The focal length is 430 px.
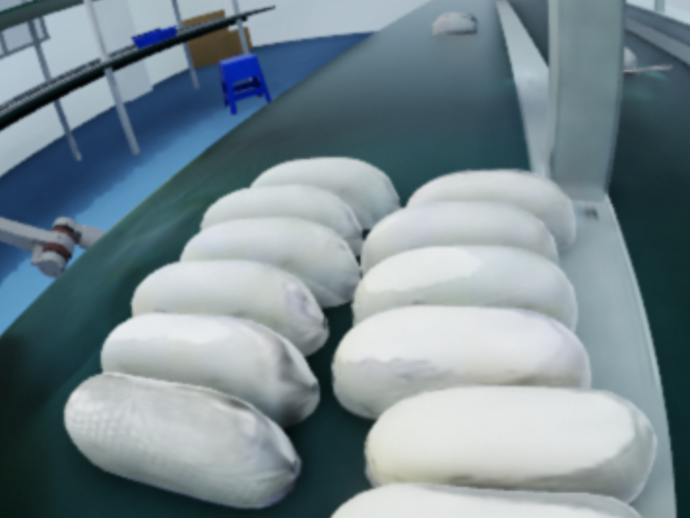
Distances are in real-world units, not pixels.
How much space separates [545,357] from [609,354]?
59 mm

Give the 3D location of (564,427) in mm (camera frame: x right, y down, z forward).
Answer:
(57, 44, 97)

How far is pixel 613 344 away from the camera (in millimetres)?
158

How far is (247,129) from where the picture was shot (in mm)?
446

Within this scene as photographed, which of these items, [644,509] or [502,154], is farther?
[502,154]

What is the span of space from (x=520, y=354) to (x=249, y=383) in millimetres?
89

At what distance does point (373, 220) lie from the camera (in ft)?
0.82

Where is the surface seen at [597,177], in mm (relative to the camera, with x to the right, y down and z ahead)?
(157, -50, 233)

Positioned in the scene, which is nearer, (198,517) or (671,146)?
(198,517)

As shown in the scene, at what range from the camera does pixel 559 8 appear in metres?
0.18

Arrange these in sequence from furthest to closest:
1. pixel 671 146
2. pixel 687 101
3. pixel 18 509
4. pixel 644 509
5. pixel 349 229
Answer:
1. pixel 687 101
2. pixel 671 146
3. pixel 349 229
4. pixel 18 509
5. pixel 644 509

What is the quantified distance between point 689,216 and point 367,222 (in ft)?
0.73

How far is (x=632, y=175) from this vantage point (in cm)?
27.7

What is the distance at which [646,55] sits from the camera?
2.046ft

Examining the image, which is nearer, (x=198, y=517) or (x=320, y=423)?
(x=198, y=517)

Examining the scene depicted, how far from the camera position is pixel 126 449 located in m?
0.12

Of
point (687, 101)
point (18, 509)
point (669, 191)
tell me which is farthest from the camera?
point (687, 101)

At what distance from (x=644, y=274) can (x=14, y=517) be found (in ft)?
1.06

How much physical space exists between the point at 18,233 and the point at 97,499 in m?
0.58

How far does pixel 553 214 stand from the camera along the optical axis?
20.0 cm

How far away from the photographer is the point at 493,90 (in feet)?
1.48

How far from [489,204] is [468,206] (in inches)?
0.41

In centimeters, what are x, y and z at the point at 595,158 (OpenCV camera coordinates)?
(15.2, -6.0, 22.6)
